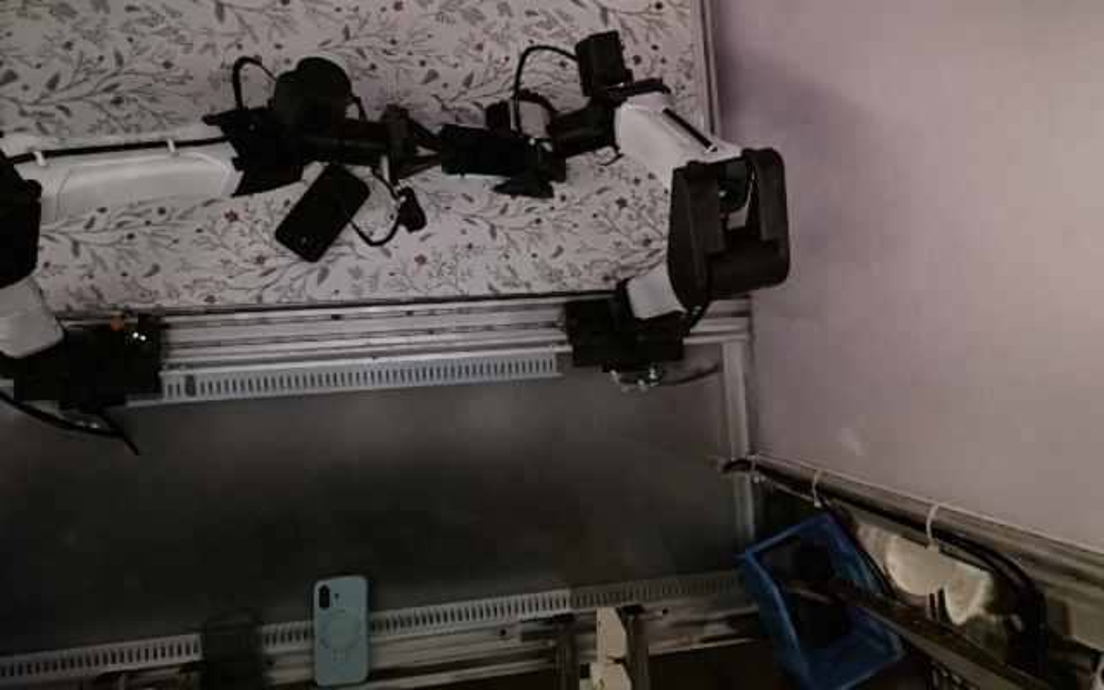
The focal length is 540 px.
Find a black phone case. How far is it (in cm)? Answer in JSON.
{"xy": [314, 223], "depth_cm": 81.9}
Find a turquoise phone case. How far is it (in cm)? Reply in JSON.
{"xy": [330, 654], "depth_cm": 78.5}
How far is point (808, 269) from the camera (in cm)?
75.2
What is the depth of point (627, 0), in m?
0.92
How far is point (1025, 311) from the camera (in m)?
0.45
